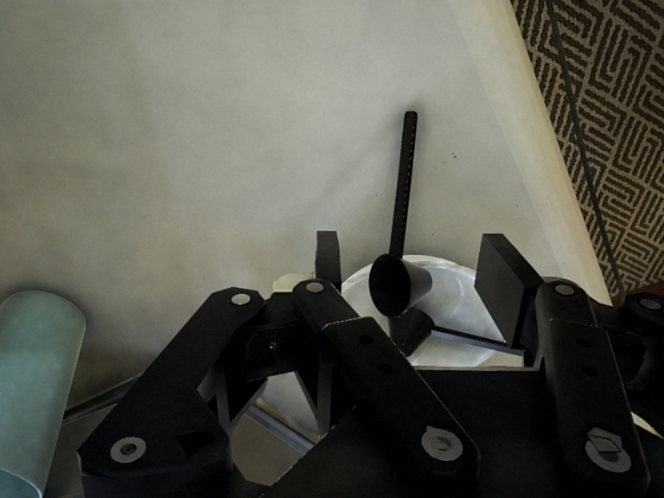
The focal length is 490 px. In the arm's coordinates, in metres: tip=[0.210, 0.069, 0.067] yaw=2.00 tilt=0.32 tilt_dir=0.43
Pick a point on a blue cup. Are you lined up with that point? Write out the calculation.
Blue cup: at (0, 427)
Where the gripper would land: (377, 101)
Gap right in the picture ~ -0.208 m
Gap up in the picture ~ -0.147 m
Picture right, in the arm's axes = (cos(yaw), sin(yaw)) = (cos(2.00), sin(2.00)) = (-0.416, 0.909)
Picture up, in the arm's axes = (-sin(yaw), cos(yaw)) = (-0.909, -0.416)
Move = gap right * picture right + gap up * picture up = -0.208 * (-0.416, 0.909) + (-0.147) * (-0.909, -0.416) = (0.220, -0.128) m
New position = tip + move = (0.210, 0.069) + (0.220, -0.128) = (0.430, -0.059) m
Distance to move = sqrt(0.220**2 + (-0.128)**2) = 0.255 m
Lined up (within 0.02 m)? 0.255 >= 0.02, so no
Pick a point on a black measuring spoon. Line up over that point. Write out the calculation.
Black measuring spoon: at (399, 296)
Where the gripper would land: (377, 101)
Gap right in the picture ~ 0.019 m
Gap up in the picture ~ -0.101 m
Picture right, in the arm's axes = (cos(yaw), sin(yaw)) = (cos(2.00), sin(2.00)) = (-0.416, 0.909)
Picture up, in the arm's axes = (-sin(yaw), cos(yaw)) = (-0.909, -0.416)
Move = gap right * picture right + gap up * picture up = 0.019 * (-0.416, 0.909) + (-0.101) * (-0.909, -0.416) = (0.084, 0.059) m
New position = tip + move = (0.210, 0.069) + (0.084, 0.059) = (0.294, 0.128) m
Distance to move = sqrt(0.084**2 + 0.059**2) = 0.103 m
Lined up to begin with (within 0.02 m)? 0.103 >= 0.02, so no
